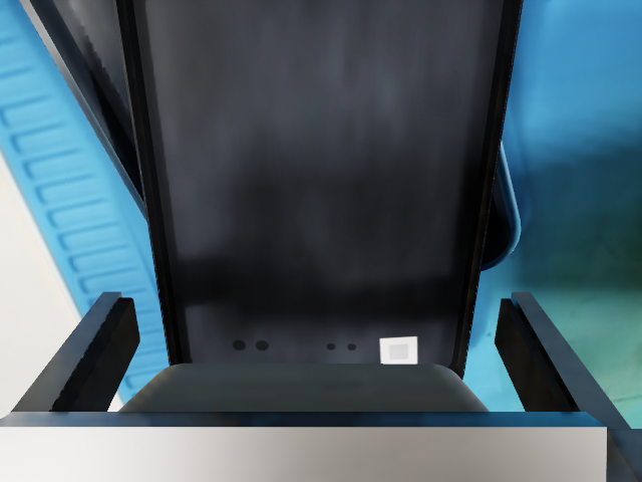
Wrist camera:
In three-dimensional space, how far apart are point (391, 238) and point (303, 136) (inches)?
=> 1.3 inches
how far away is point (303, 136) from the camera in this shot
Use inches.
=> 4.9 inches
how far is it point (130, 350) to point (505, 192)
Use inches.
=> 3.6 inches
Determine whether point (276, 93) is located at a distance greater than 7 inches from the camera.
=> no
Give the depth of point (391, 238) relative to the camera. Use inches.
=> 5.3 inches
